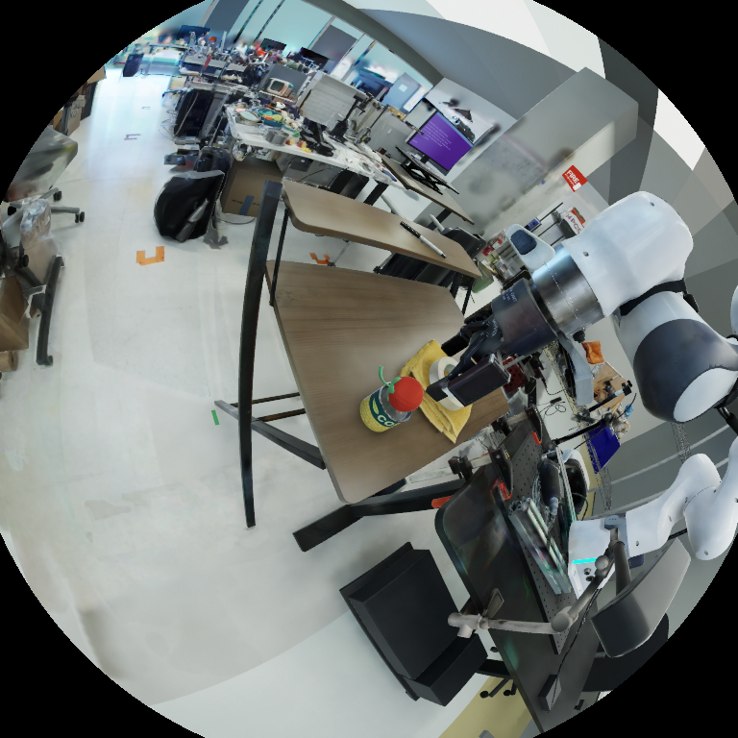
Between the spot at pixel [564, 458] and the black cylindrical handle near [555, 489], the one closer to the camera is the black cylindrical handle near [555, 489].
The depth at the red tomato near [402, 397] is 0.377 metres.
The straight-line distance between the spot at pixel [567, 437] and the red tomato near [402, 397] is 0.668 metres.
The spot at pixel [299, 470] sits 1.030 metres from the camera.
The spot at pixel [567, 437] is at a depth of 0.687 metres.
In this image, the depth of the spot at pixel [105, 373] is roughly 0.702 metres.
Of the pair the spot at pixel [124, 339] and the spot at pixel [102, 430], the one farther out is the spot at pixel [124, 339].
The depth of the spot at pixel [552, 479] is 0.496 metres.
